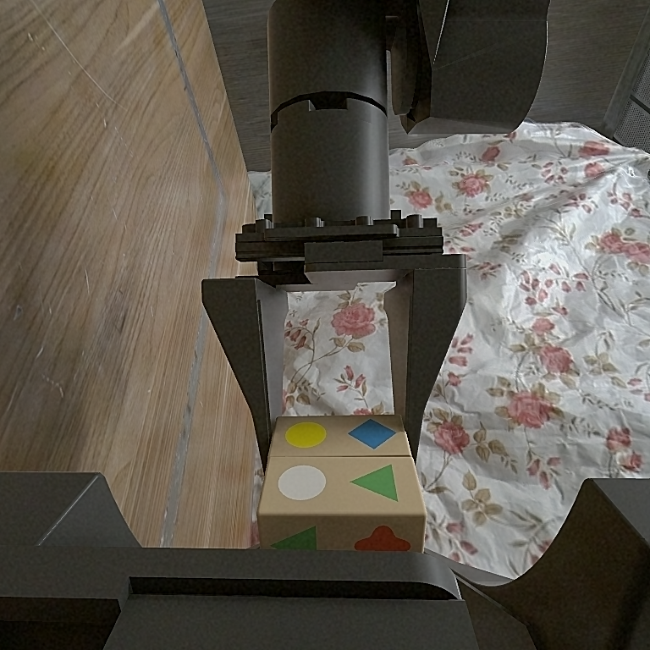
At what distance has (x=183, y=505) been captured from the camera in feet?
1.232

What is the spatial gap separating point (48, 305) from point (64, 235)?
1.84 inches

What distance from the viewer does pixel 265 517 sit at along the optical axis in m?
0.123

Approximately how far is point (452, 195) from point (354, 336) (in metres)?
0.455

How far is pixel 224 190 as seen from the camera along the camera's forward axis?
0.645m

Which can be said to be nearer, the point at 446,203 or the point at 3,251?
the point at 3,251

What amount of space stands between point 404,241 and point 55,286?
19.6 cm

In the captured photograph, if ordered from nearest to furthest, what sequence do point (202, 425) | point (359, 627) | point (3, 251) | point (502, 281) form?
point (359, 627), point (3, 251), point (202, 425), point (502, 281)

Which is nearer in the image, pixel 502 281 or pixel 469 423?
pixel 469 423

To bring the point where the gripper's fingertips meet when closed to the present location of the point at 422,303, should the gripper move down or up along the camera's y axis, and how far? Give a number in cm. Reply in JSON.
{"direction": "up", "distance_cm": 8.8}

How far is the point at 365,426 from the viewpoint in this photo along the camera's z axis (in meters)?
0.159

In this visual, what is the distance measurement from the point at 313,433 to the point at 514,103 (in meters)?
0.171

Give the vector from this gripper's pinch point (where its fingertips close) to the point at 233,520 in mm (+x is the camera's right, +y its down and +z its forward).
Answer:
(-115, 157, 365)

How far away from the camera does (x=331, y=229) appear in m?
0.156

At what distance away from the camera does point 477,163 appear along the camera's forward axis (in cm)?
100.6

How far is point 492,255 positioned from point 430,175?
11.15 inches

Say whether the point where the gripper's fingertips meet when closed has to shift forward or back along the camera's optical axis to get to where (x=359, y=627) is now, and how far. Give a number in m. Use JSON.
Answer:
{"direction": "back", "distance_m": 0.114}

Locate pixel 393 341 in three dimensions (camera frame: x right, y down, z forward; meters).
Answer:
(0.032, 0.008, 0.195)

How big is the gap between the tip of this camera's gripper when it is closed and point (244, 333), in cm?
8.4

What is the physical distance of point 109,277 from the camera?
0.968ft

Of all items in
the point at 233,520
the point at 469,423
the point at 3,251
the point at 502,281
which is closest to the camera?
the point at 3,251

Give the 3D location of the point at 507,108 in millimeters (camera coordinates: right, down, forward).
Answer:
(84, -99, 195)

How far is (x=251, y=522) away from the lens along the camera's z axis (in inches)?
23.48

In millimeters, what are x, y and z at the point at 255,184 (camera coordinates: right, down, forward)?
(-164, -331, 998)

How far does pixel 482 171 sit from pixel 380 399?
62.1 centimetres

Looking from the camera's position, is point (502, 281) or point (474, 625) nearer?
point (474, 625)

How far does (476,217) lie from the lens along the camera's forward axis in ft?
2.948
